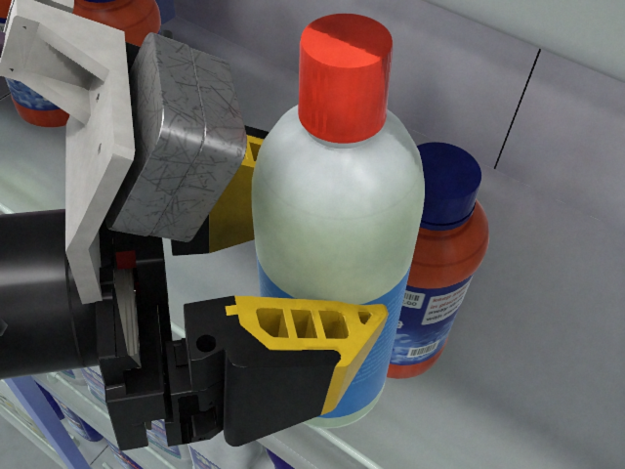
Relative to the camera, the red capped bottle seen at (349, 161) sits at a depth of 7.6 in.
Between the white guard rail seen at (326, 435) and the red capped bottle seen at (349, 161), the distance is 9.1 in.
The distance from the camera to the white guard rail seen at (326, 435) is 14.9 in.
Looking at the spot at (275, 323) and the spot at (51, 16), the camera sits closer to the spot at (51, 16).
From the lens, the spot at (128, 156) is about 6.0 in away.
The range from the camera to the spot at (40, 54) is 6.8 in.
